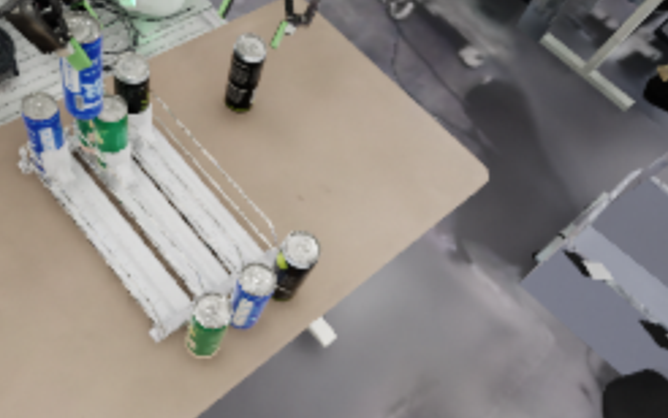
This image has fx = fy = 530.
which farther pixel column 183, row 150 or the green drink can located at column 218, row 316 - pixel column 183, row 150
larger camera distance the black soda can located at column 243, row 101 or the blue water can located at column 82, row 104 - the black soda can
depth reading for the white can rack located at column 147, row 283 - 0.768m
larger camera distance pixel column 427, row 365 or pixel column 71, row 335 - pixel column 427, row 365
